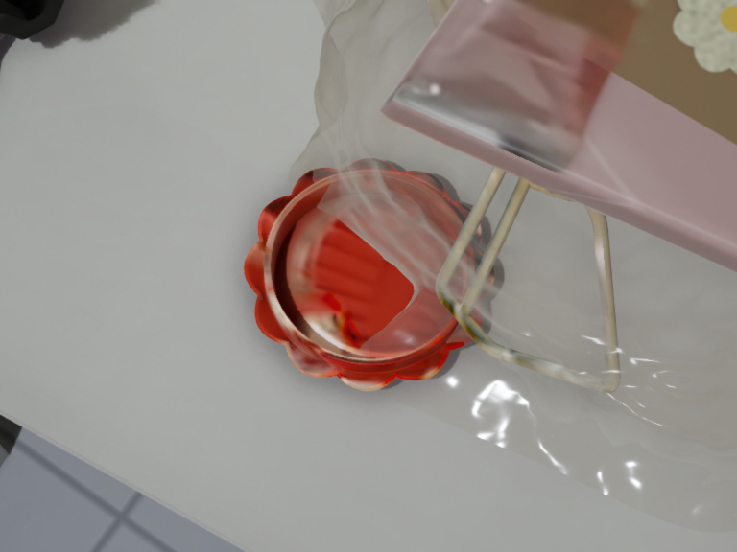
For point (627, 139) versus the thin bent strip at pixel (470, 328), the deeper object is the thin bent strip at pixel (470, 328).
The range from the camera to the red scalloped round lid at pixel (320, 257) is 59.6 centimeters.
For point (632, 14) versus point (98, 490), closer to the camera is point (632, 14).
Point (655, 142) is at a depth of 46.6 centimeters.
